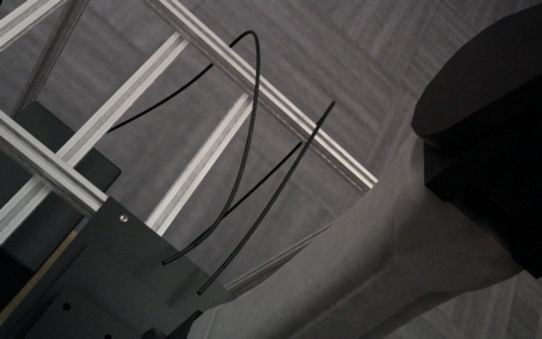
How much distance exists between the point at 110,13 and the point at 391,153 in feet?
2.83

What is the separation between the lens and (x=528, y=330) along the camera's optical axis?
1858mm

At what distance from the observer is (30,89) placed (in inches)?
36.97

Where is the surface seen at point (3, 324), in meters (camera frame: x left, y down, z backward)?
(0.202, 0.117, -0.488)

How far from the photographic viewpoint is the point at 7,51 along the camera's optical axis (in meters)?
1.33

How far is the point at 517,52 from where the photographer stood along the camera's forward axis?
236mm

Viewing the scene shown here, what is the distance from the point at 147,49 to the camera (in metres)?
1.53

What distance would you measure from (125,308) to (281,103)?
12.67 inches

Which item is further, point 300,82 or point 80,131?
point 300,82

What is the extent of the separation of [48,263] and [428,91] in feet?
3.10

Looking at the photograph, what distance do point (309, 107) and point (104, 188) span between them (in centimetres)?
92.3

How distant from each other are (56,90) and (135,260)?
2.891ft

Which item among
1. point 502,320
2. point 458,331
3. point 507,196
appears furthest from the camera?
point 502,320

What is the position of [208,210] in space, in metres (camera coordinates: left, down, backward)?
(0.138, 0.090, -1.432)

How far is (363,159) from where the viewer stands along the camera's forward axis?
5.857 ft

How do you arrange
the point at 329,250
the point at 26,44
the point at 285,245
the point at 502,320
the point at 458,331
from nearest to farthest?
the point at 329,250, the point at 26,44, the point at 285,245, the point at 458,331, the point at 502,320

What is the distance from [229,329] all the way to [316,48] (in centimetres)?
159.2

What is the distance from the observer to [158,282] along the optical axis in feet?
1.88

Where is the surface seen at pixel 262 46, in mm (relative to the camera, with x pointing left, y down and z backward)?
(22, -332, -1758)

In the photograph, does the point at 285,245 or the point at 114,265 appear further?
the point at 285,245

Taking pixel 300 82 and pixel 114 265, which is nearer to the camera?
pixel 114 265

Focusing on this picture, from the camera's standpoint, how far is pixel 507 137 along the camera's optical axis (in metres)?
0.24

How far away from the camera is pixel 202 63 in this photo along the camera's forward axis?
161.0 centimetres
